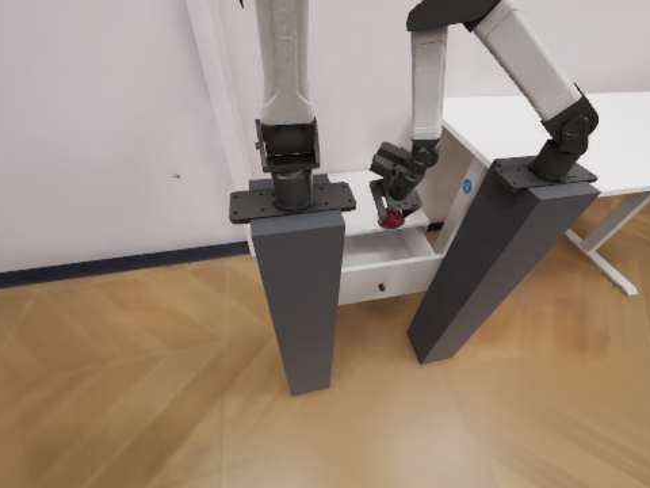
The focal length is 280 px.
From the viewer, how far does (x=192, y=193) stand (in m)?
1.15

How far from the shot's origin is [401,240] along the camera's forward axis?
1131 mm

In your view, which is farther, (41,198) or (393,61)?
(41,198)

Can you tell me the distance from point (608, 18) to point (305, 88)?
1.34m

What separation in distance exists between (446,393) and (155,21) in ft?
4.79

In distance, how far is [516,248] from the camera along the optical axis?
58.4 cm

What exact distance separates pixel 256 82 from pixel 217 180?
1.345 ft

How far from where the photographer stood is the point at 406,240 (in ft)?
3.58

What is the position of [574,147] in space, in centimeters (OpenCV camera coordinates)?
(42.6, -16.5, 45.2)

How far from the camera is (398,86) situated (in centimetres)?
96.9

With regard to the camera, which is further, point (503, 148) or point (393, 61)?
point (393, 61)

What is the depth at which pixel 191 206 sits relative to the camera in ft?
3.90

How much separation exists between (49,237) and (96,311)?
33.8cm

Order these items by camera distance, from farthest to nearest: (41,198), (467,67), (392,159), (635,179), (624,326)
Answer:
(624,326) → (41,198) → (467,67) → (635,179) → (392,159)

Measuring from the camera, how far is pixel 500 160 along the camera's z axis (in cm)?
56.7

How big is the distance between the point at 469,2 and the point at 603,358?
143.4cm

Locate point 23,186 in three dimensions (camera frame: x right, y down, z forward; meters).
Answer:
(-1.012, -0.195, 1.007)

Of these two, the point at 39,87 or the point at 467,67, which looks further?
the point at 467,67

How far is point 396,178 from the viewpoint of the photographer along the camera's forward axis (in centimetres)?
65.4

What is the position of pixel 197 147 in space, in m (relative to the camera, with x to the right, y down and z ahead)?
(-0.446, -0.342, 1.016)

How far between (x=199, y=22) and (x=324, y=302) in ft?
2.59

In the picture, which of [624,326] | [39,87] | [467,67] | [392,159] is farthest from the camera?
[624,326]

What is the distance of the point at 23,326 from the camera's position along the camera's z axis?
1.18 meters
